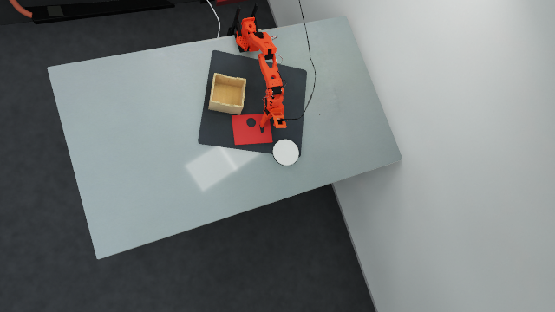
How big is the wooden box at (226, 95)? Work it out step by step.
True size ≈ 13.4 cm
Edge pixels: (224, 111), (230, 77)
Apparent size = √((230 − 224)² + (111 − 77)²) = 35 px
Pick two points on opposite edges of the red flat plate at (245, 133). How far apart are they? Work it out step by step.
True size ≈ 14.8 cm
Edge pixels: (233, 130), (270, 127)
Apparent size = √((270 − 233)² + (130 − 127)²) = 37 px
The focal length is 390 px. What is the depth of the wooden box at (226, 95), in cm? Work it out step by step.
Depth = focal length × true size ÷ apparent size = 390 × 13.4 ÷ 35 = 149.3 cm
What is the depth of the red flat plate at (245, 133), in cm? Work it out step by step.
Depth = focal length × true size ÷ apparent size = 390 × 14.8 ÷ 37 = 156.0 cm
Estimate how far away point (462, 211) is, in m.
1.444
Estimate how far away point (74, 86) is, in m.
1.399
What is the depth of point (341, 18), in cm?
177.9
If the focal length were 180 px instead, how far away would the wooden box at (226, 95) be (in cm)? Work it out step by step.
Depth = focal length × true size ÷ apparent size = 180 × 13.4 ÷ 35 = 68.9 cm
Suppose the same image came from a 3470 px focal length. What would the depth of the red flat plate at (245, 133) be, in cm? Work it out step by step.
Depth = focal length × true size ÷ apparent size = 3470 × 14.8 ÷ 37 = 1388.0 cm
